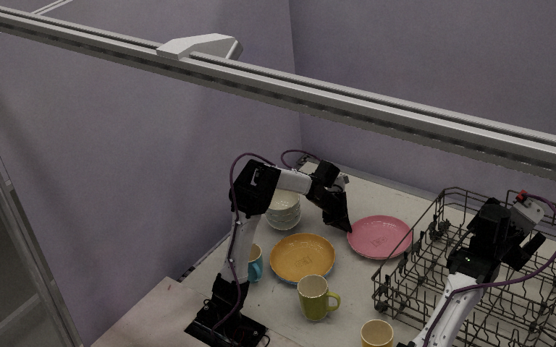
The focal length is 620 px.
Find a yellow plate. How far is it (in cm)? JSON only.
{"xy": [286, 259], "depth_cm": 187.0}
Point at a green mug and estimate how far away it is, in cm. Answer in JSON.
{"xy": [311, 290], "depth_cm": 170.6}
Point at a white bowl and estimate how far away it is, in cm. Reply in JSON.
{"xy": [284, 227], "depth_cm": 194.6}
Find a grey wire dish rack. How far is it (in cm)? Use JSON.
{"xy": [379, 306], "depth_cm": 165.2}
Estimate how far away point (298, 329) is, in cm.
167.0
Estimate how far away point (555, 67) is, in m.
1.601
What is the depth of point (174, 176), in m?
1.775
